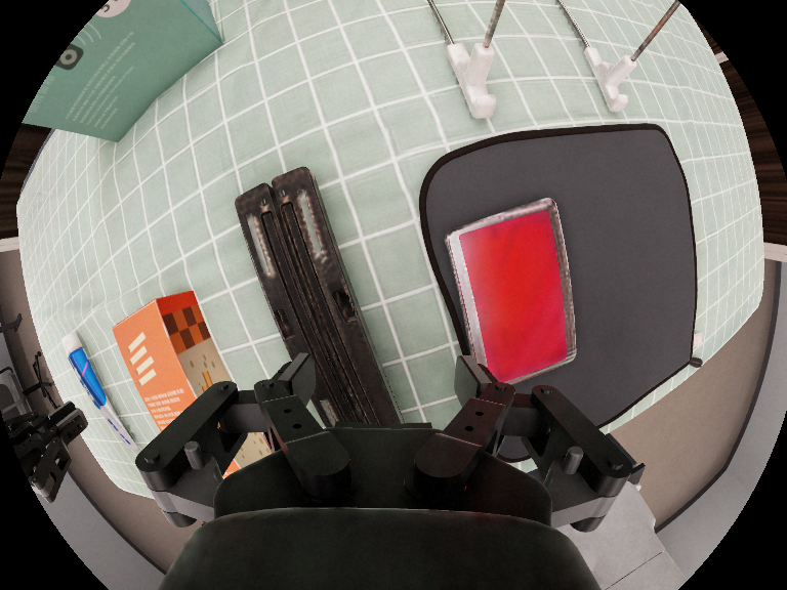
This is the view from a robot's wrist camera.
Between the wire stand seen at column 481, row 108 and the black folded laptop stand seen at column 291, row 255, my fingertips are closest to the black folded laptop stand.
Between the red ink pad case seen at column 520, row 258 and the point at column 604, row 368, my fingertips are closest to the red ink pad case.
Between the point at column 416, row 118 and the point at column 409, row 166, my fingertips are closest to the point at column 409, row 166.
